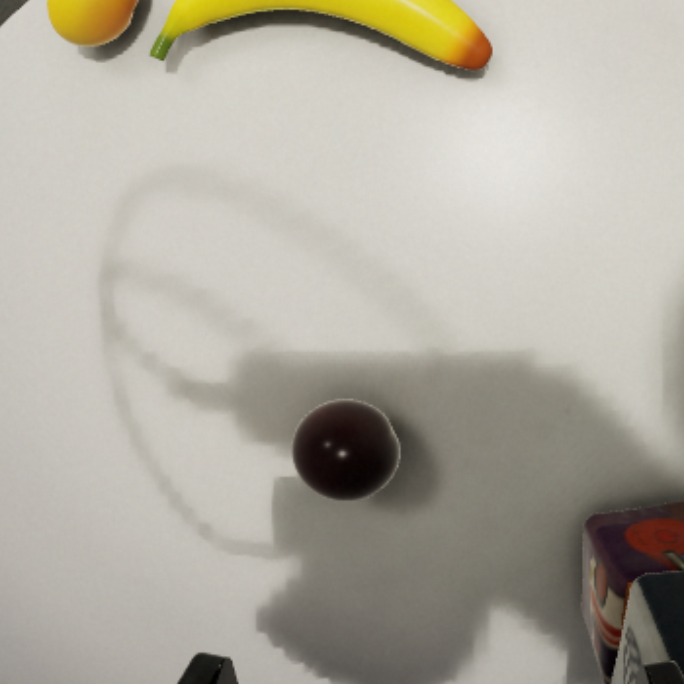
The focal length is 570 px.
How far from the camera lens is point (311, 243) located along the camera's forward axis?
0.30m

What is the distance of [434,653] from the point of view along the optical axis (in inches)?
13.20

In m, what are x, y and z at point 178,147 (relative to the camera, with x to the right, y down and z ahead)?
(-0.096, -0.107, 0.306)

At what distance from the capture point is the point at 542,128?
0.26 metres

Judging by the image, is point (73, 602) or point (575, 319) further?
point (73, 602)

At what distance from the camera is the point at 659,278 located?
26.3cm

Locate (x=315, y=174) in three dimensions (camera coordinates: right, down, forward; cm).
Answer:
(-1.5, -8.7, 29.2)

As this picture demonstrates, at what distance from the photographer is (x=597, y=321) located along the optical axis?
0.901 ft

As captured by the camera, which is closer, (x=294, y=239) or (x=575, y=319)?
(x=575, y=319)

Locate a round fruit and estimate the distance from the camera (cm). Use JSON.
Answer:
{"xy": [88, 16], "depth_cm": 26.2}

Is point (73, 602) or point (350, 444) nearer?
point (350, 444)

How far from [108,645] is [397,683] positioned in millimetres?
231

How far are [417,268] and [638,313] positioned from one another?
119 millimetres

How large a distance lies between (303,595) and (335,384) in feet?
0.47

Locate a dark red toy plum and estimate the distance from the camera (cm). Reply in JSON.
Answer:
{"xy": [344, 456], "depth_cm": 26.3}

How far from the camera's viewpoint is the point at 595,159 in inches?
10.19

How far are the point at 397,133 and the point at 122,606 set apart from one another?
379 mm

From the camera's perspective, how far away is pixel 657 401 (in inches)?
10.83

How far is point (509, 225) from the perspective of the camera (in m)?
0.28
